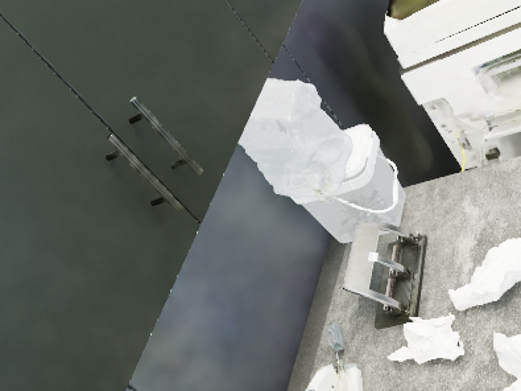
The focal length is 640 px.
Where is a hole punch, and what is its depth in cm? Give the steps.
Location: (400, 259)
Endpoints: (377, 329), (390, 224)
Span in pixels = √((390 − 377)² + (329 − 224)²) = 106 px
Physical span ≈ 26.5 cm
Distance from the camera = focal length × physical span ÷ span in pixels = 640 × 26.5 ÷ 106 = 160.0 cm
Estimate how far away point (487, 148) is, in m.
2.016
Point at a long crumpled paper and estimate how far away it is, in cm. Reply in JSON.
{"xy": [495, 267], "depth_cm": 134.3}
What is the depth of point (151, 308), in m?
0.899
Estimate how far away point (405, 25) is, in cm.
181.5
